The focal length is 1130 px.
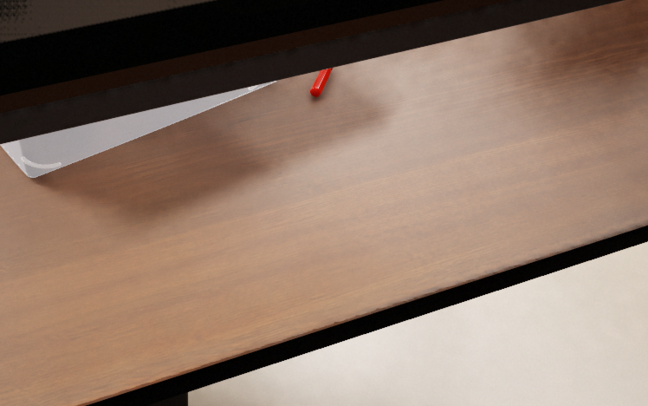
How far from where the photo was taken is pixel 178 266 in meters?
0.99

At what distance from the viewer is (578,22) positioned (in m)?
1.31

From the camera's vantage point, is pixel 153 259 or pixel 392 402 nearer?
pixel 153 259

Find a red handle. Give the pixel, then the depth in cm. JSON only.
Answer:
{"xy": [320, 77], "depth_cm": 118.5}

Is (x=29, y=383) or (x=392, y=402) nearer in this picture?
(x=29, y=383)

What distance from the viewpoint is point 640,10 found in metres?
1.34

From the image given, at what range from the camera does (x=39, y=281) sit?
0.97m

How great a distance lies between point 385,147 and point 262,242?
0.18 m

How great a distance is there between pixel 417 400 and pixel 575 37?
74.5 centimetres

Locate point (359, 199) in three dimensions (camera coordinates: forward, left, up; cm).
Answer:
(107.1, -3.4, 0.4)

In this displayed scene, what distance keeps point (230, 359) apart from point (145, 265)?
0.412ft

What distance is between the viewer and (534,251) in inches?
40.93

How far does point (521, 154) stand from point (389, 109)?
14.3 centimetres

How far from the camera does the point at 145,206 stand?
1.04 metres

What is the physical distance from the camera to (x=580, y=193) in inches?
43.35

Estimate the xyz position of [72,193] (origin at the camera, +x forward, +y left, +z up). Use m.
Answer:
(1.047, 0.233, 0.009)

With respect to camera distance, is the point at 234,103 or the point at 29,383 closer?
the point at 29,383

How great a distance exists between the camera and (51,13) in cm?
59.0
